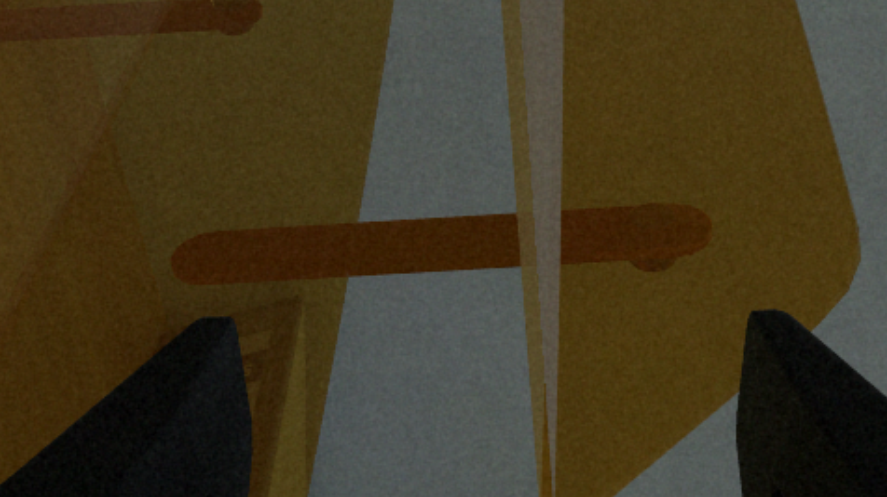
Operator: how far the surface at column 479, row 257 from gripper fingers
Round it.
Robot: Around 4 inches, I'd say.
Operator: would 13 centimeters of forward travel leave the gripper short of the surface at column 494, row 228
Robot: no
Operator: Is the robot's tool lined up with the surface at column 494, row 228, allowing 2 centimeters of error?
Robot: no
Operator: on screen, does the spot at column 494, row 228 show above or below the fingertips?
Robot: The spot at column 494, row 228 appears above the fingertips in the shot.
